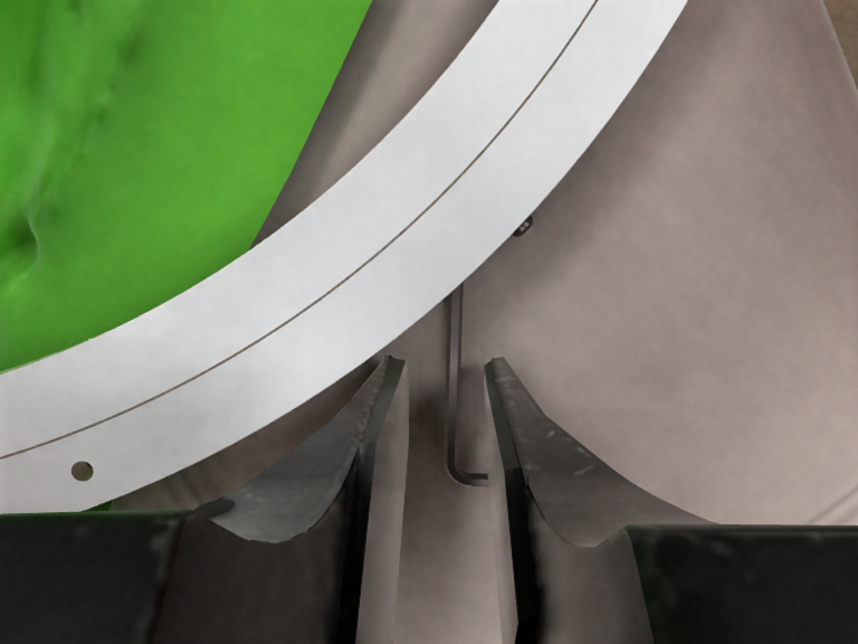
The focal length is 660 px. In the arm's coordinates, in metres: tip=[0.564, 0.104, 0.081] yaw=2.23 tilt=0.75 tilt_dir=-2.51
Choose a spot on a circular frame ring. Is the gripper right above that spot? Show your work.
Circular frame ring: pixel (491, 182)
Where the gripper would land: (441, 342)
Error right in the picture ≈ 0.010 m
Error up in the picture ≈ 0.037 m
Picture right, in the arm's axes = (cos(yaw), sin(yaw)) = (cos(2.23), sin(2.23)) = (-0.612, 0.790)
Picture up, in the arm's axes = (-sin(yaw), cos(yaw)) = (-0.790, -0.612)
Move = error right * picture right + error up * picture up = 0.010 * (-0.612, 0.790) + 0.037 * (-0.790, -0.612) = (-0.035, -0.015) m
Target = tip + move = (0.564, 0.104) + (-0.035, -0.015) = (0.529, 0.089) m
Length of the move = sqrt((-0.035)^2 + (-0.015)^2) = 0.038 m
Lined up (within 0.02 m)? 0.038 >= 0.02, so no
